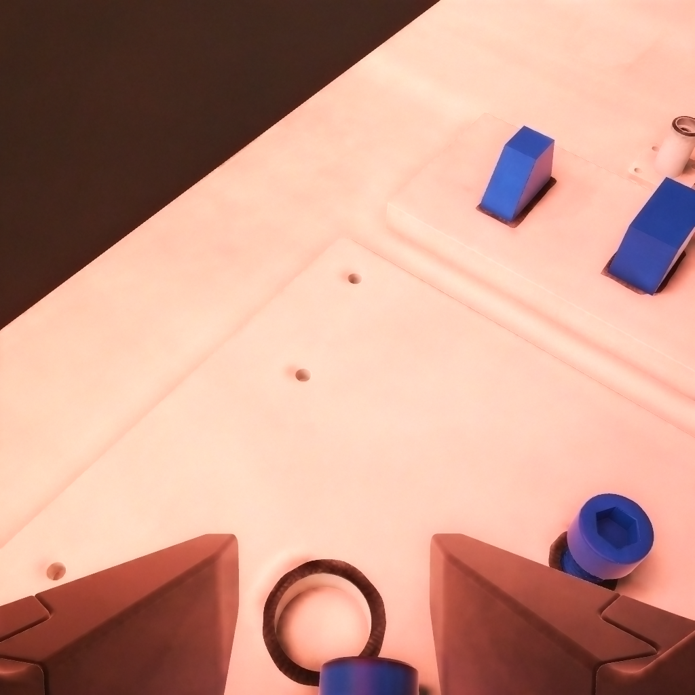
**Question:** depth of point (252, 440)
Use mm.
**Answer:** 153 mm.

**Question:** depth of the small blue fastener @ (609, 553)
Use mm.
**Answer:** 123 mm.

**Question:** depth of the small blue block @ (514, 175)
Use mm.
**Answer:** 186 mm.

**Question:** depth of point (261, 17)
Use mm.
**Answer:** 271 mm.

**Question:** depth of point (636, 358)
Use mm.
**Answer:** 176 mm.

